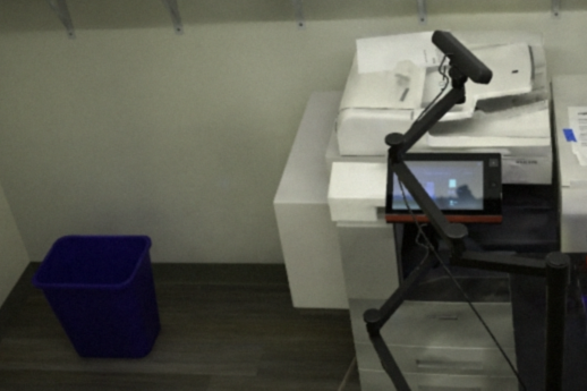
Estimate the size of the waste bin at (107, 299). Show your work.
Real size ≈ 44.4 cm
Opposite edges: (95, 358), (97, 235)
Size in pixels = √((97 - 95)² + (358 - 235)²) = 123 px
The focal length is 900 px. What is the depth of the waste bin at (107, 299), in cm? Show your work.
Depth = focal length · real size / size in pixels = 900 · 44.4 / 123 = 324.9 cm
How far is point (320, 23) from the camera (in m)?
2.89
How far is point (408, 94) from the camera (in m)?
2.38
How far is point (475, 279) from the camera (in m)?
2.35
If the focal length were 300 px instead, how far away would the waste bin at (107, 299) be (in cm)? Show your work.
Depth = focal length · real size / size in pixels = 300 · 44.4 / 123 = 108.3 cm
